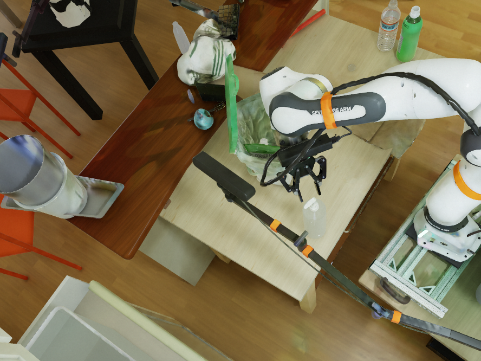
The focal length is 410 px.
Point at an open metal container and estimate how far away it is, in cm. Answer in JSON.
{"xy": [40, 181], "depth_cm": 115.3}
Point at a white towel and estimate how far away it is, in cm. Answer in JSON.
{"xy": [201, 63], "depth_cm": 138.6}
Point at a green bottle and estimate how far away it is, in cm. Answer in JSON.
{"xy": [408, 42], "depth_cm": 142.3}
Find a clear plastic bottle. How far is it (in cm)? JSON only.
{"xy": [387, 32], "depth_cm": 145.2}
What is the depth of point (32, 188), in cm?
114.8
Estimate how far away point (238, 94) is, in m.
1.419
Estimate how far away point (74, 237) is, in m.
2.555
